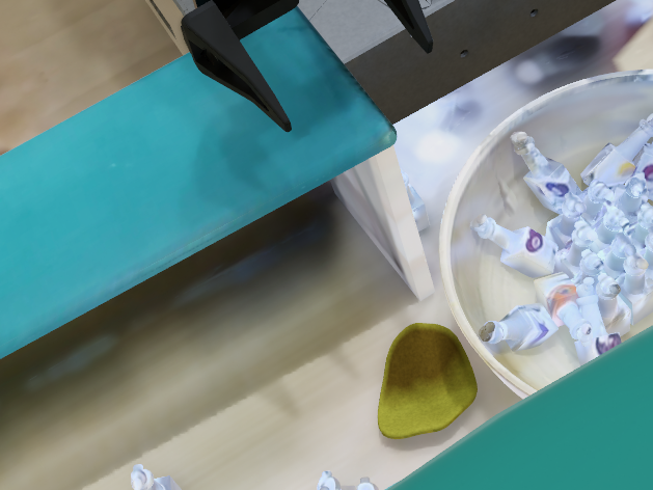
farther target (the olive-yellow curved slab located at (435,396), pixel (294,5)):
The olive-yellow curved slab located at (435,396).
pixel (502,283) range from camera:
0.908 m.
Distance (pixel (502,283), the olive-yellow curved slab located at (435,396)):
0.097 m.
